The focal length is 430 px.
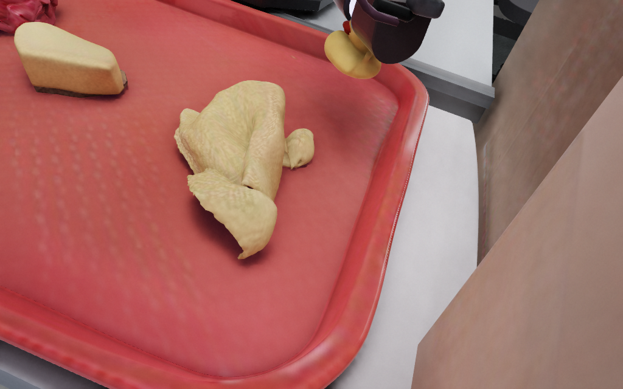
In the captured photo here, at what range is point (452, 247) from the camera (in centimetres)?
23.2

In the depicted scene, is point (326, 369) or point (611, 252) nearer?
point (611, 252)

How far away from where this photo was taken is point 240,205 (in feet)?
0.572

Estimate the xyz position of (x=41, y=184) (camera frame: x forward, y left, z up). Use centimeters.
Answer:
(19.4, 12.2, 0.5)

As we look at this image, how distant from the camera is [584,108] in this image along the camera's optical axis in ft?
0.598

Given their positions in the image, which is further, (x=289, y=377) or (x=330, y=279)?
(x=330, y=279)

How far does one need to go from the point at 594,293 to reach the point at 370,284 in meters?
0.101

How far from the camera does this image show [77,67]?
9.04 inches

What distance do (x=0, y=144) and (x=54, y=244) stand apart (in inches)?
2.78

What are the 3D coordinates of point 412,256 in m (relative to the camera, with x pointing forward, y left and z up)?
(0.220, -0.052, -0.032)

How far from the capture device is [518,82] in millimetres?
303

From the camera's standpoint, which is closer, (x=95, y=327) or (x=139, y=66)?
(x=95, y=327)

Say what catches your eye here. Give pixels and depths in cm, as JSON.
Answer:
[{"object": "yellow cloth", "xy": [239, 127], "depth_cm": 21.5}, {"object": "yellow wedge", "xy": [48, 51], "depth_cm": 22.7}]

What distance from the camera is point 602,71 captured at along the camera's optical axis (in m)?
0.180

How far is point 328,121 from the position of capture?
28.3 centimetres

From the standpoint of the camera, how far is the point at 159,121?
0.805ft

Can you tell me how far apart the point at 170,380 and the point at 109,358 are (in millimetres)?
20

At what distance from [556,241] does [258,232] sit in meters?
0.108
